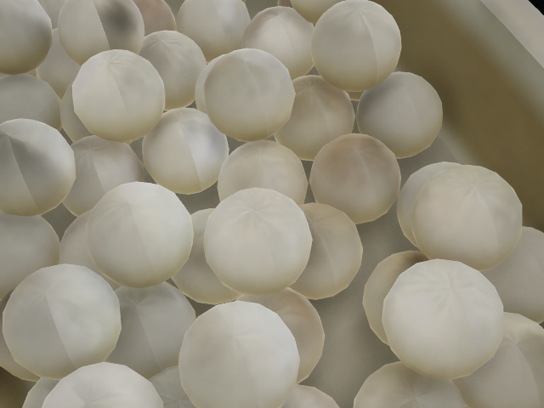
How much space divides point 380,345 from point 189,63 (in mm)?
158

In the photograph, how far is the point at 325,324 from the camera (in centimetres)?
29.0

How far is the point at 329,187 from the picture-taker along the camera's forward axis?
291 mm

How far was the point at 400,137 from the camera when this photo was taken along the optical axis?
308mm

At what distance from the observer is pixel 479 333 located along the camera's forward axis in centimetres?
21.5

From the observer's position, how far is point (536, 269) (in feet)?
0.84

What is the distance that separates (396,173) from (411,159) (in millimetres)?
42

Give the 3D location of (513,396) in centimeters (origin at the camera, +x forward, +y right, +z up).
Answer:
(23.4, 8.0, -6.4)

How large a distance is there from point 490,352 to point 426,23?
0.527ft

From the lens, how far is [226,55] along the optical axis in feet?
0.96

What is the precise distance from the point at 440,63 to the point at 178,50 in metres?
0.12

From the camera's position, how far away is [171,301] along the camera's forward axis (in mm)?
262

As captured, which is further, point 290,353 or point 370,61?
point 370,61

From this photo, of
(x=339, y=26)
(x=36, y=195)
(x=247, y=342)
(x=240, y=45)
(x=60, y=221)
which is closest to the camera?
(x=247, y=342)

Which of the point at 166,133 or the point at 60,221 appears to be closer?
the point at 166,133

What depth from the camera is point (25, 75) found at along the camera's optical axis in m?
0.34

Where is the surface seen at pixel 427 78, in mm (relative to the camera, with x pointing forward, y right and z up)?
(333, 73, 59)
